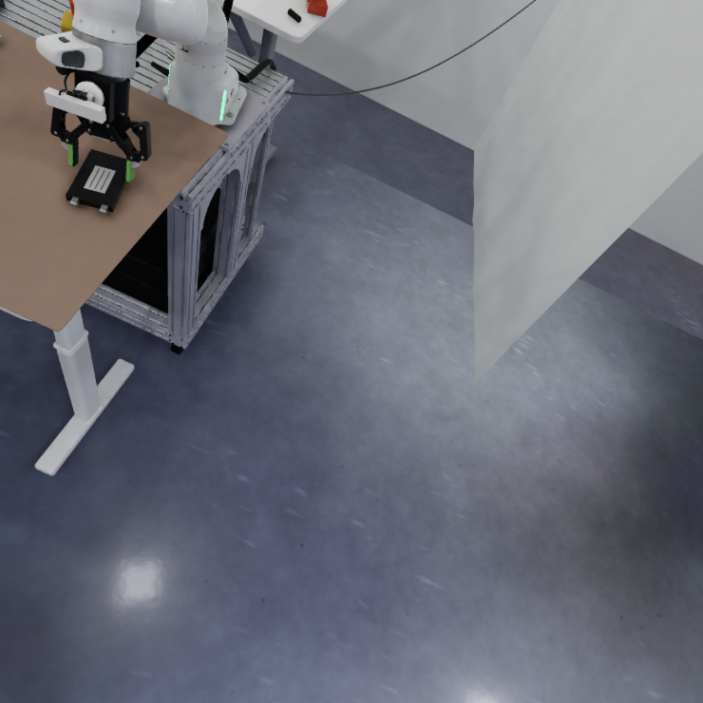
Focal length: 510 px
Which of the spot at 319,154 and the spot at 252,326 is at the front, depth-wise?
The spot at 252,326
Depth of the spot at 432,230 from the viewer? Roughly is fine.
Roughly 2.5 m
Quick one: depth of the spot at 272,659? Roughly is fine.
Roughly 1.4 m
